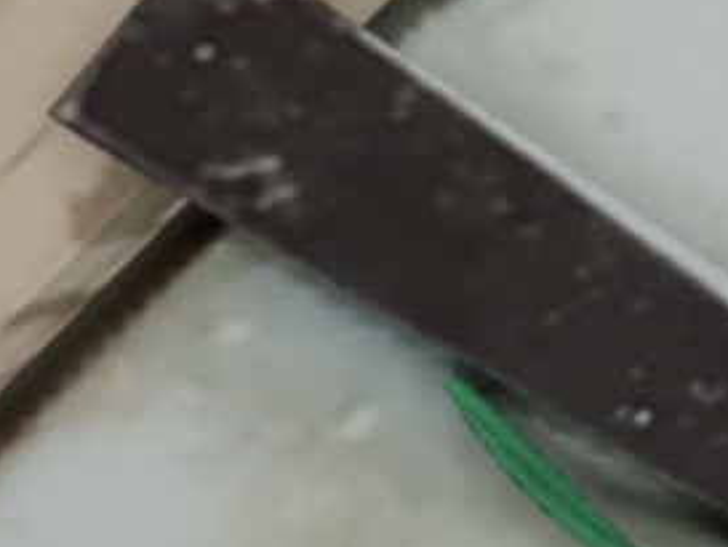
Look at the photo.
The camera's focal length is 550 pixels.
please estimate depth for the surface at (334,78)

3.5 inches

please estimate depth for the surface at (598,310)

3.4 inches

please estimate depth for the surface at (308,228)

3.4 inches

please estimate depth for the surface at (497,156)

3.5 inches

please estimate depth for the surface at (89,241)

4.1 inches

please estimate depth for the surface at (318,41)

3.5 inches

